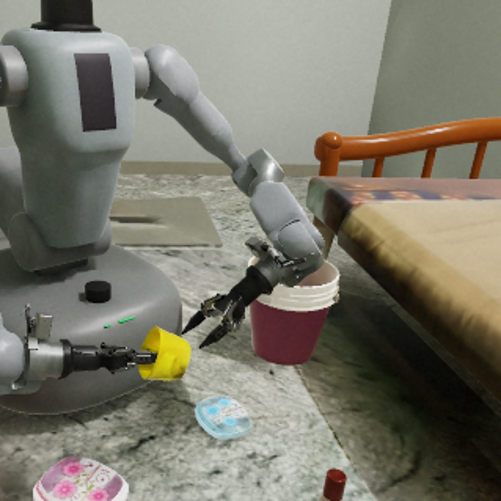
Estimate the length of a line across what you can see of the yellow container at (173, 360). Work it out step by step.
Physical size ~ 9.4 cm
Edge pixels: (154, 379), (174, 334)
Apparent size = sqrt((174 - 154)**2 + (379 - 334)**2) = 49 px
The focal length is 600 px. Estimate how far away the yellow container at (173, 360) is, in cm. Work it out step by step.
Distance from the camera = focal length * physical size / apparent size = 600 * 9.4 / 49 = 115.1 cm
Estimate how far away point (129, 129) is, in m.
1.263
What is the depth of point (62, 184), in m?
1.245
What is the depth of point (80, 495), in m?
1.145
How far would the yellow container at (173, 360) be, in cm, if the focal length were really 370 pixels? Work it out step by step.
Distance from the camera = focal length * physical size / apparent size = 370 * 9.4 / 49 = 71.0 cm
